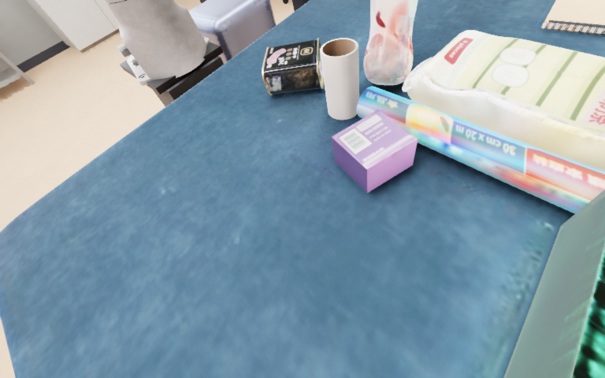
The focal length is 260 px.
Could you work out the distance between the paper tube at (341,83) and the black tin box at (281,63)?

134 millimetres

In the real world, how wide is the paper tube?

46 millimetres

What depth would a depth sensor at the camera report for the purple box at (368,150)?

289 millimetres

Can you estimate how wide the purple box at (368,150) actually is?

85 millimetres

